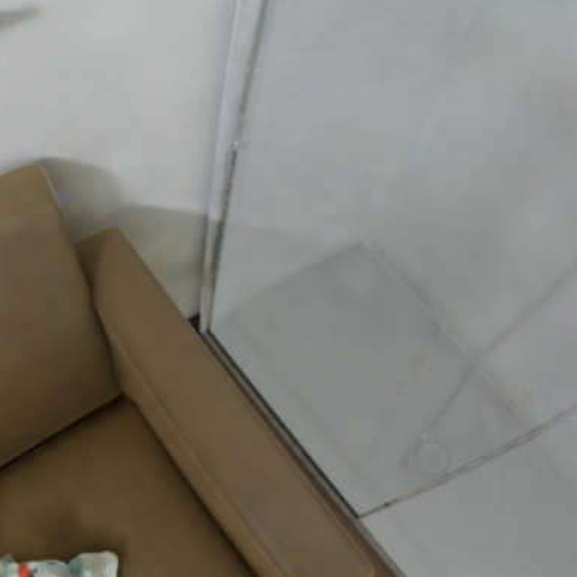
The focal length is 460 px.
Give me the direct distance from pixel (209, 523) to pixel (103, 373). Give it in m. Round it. 0.33 m.
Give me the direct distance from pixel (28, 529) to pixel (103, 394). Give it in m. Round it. 0.29 m.
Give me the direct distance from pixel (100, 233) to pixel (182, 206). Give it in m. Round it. 0.27 m.
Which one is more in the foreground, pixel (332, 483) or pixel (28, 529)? Pixel (28, 529).
